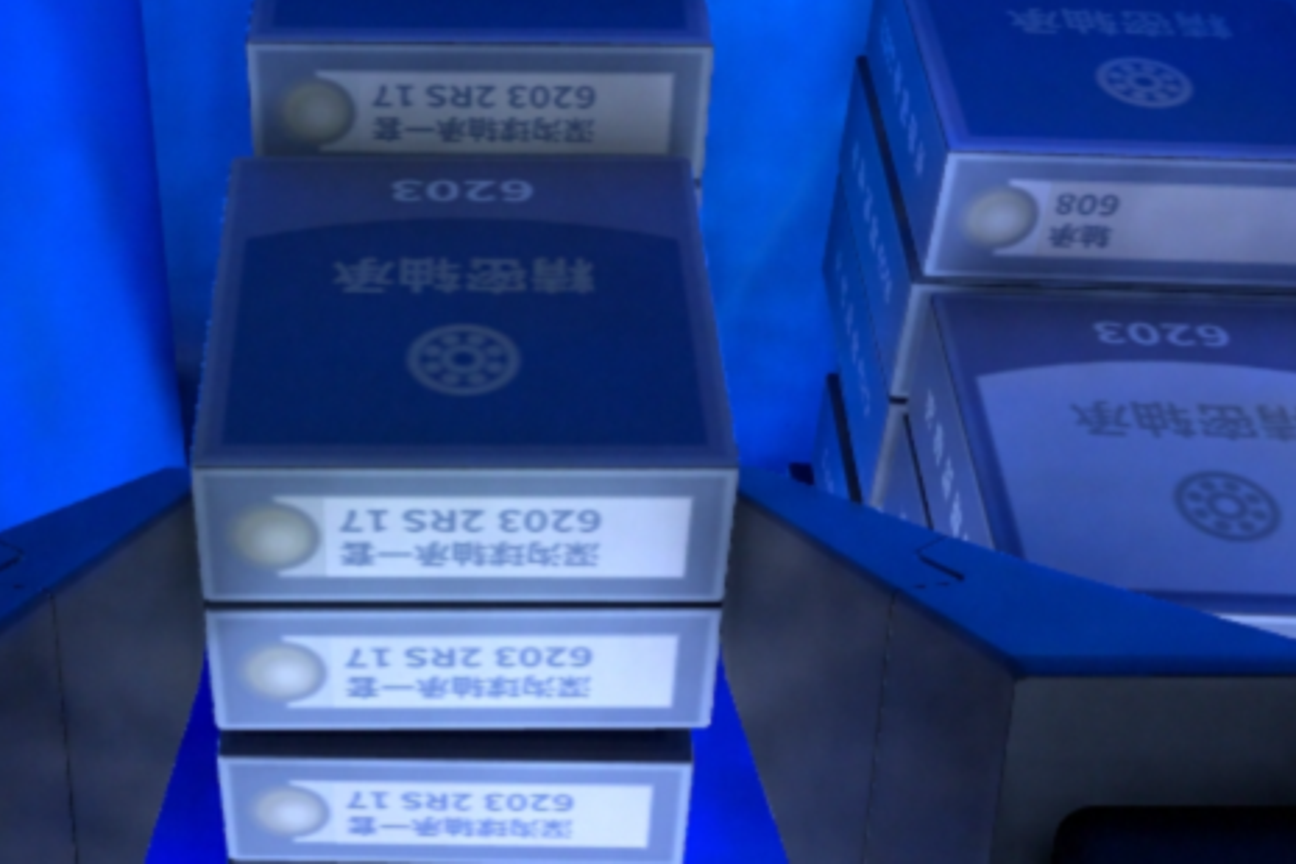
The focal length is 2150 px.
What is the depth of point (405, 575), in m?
0.183
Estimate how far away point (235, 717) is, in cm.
19.4
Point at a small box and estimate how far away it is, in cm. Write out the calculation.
Location: (397, 338)
Opposite edges: (200, 379), (727, 379)
Size in the image = 727 - 200 = 527 px
True size ≈ 4.5 cm
Depth = focal length * true size / size in the image = 2150 * 4.5 / 527 = 18.4 cm
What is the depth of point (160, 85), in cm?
26.3
